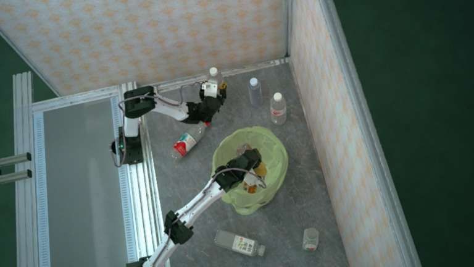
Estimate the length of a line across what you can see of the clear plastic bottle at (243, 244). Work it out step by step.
Real size: about 18.6 cm
Endpoints: (215, 236), (260, 250)
Size in pixels = sqrt((260 - 215)^2 + (250 - 236)^2) = 47 px
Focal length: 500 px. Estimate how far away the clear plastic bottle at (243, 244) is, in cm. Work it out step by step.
Depth = focal length * real size / size in pixels = 500 * 18.6 / 47 = 197.9 cm
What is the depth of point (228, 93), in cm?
230.1
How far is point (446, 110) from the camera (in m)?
3.00
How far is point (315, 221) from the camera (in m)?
2.04
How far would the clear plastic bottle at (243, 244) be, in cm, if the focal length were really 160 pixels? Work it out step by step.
Depth = focal length * real size / size in pixels = 160 * 18.6 / 47 = 63.3 cm
